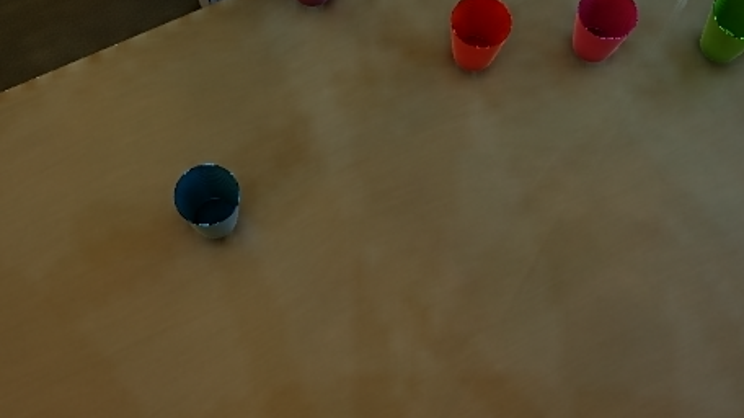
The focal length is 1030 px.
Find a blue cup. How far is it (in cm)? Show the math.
Pixel: (196, 188)
Endpoints: (207, 164), (207, 236)
Size in pixels = 236 - 164 = 72 px
Actual size ≈ 8.5 cm
Distance = focal length × actual size / size in pixels = 1030 × 8.5 / 72 = 121.6 cm
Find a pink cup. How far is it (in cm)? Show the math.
Pixel: (606, 30)
Endpoints: (579, 0), (621, 43)
Size in pixels = √((621 - 579)² + (43 - 0)²) = 60 px
Actual size ≈ 7.9 cm
Distance = focal length × actual size / size in pixels = 1030 × 7.9 / 60 = 135.6 cm
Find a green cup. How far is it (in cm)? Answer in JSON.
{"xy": [731, 30], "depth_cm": 138.7}
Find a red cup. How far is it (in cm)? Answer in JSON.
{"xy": [485, 31], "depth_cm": 136.0}
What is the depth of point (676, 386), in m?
1.231
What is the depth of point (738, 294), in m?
1.272
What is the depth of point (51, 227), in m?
1.267
